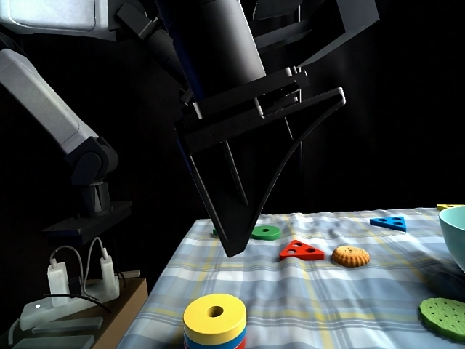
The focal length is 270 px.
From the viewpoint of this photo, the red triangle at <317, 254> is 31cm away.
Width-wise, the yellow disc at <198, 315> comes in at 4cm.
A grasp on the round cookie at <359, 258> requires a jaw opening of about 4cm.
